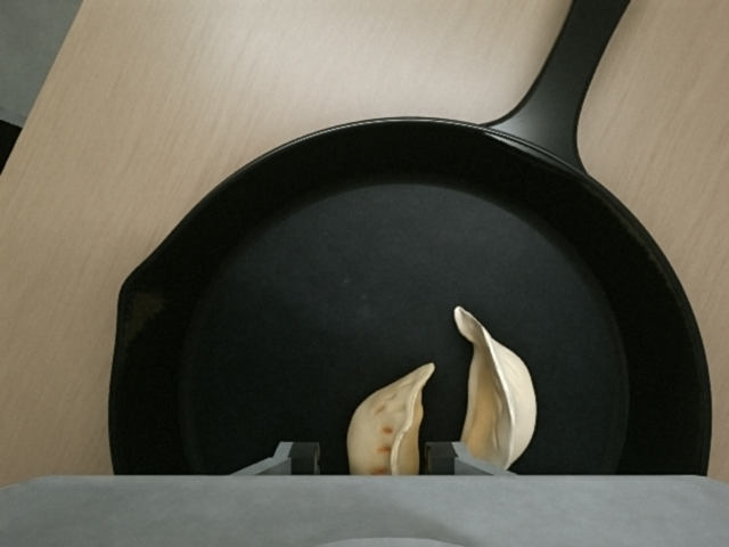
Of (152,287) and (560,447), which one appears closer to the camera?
(152,287)

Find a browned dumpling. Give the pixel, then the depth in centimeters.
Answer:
(394, 415), 17.6 centimeters

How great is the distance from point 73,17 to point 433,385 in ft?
3.60

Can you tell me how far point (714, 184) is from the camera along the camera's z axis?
7.86 inches

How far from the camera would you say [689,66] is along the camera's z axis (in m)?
0.20

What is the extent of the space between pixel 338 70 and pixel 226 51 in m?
0.05

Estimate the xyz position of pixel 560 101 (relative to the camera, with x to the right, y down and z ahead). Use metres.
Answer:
(0.068, -0.059, 0.164)

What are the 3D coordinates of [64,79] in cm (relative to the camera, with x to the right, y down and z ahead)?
(-12.7, -8.2, 20.0)

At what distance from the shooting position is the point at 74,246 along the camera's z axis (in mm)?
202

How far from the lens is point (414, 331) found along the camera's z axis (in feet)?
0.65

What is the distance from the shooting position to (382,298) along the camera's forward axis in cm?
19.7

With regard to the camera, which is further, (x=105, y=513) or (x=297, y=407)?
(x=297, y=407)

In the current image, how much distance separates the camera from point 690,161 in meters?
0.20

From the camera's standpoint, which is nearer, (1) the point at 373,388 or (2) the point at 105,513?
(2) the point at 105,513

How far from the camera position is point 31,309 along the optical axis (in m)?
0.20

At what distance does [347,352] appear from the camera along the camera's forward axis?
198mm

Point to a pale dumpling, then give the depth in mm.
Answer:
(496, 398), 176 mm

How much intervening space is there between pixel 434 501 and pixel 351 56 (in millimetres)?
171
